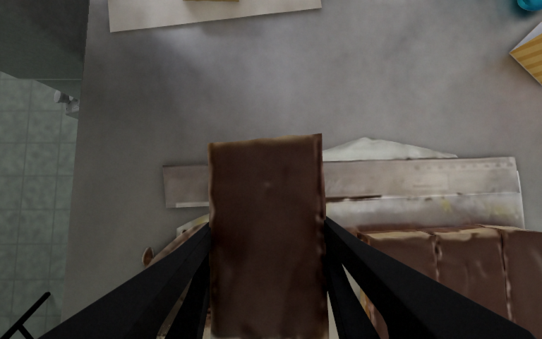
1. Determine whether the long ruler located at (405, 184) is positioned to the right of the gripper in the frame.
Yes
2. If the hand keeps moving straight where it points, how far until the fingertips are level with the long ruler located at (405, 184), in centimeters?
About 7.0 cm
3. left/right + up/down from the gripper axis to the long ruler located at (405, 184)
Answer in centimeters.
Right 12.6 cm, then down 1.9 cm
